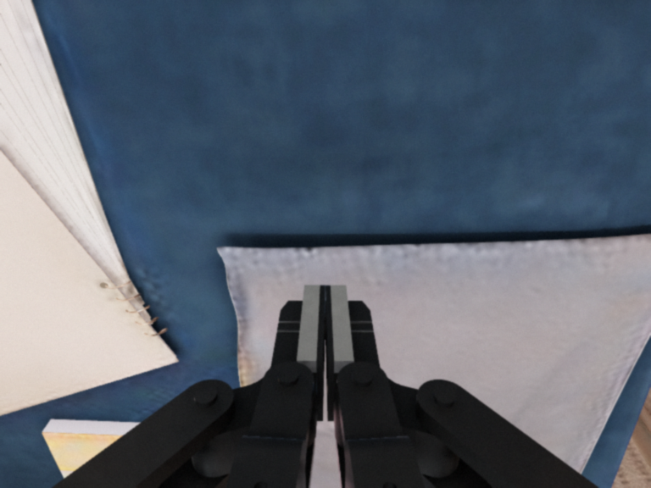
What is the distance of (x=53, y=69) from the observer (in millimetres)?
188

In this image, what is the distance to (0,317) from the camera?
25.3 centimetres

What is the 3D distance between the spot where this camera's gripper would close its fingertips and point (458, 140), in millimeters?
111

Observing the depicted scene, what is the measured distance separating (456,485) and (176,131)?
175 mm

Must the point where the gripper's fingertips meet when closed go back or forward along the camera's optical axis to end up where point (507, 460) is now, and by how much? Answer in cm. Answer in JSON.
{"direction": "back", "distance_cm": 5.7}

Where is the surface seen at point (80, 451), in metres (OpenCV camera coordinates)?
(-0.172, 0.146, 0.313)

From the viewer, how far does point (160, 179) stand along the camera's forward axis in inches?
8.45

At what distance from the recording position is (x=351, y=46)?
7.17 inches

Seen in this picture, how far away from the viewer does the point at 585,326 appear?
0.24 meters

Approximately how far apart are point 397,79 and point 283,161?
0.204 feet

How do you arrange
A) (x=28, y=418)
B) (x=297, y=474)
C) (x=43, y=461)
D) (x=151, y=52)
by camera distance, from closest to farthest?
1. (x=297, y=474)
2. (x=151, y=52)
3. (x=28, y=418)
4. (x=43, y=461)

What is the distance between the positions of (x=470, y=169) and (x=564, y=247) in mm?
63

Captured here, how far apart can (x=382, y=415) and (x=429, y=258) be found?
13.4 cm

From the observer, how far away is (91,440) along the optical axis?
0.30 metres

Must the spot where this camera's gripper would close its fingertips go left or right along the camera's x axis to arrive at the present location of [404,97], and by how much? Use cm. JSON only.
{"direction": "right", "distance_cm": 3.4}

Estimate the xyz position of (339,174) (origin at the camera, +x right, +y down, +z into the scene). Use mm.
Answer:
(7, -33, 212)

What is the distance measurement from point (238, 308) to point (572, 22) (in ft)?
0.65

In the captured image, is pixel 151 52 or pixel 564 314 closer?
pixel 151 52

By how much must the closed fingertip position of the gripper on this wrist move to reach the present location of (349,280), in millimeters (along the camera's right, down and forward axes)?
(12, -7, 81)

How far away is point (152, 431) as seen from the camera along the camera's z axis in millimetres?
92

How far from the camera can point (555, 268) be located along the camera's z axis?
0.22m

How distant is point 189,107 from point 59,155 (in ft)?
0.22

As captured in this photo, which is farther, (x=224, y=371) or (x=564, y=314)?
(x=224, y=371)

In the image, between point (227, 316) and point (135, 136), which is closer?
point (135, 136)

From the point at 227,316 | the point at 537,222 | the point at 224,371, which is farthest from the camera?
the point at 224,371

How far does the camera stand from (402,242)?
231 millimetres

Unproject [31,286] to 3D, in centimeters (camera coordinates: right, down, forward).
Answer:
(-15.9, 2.3, 24.1)
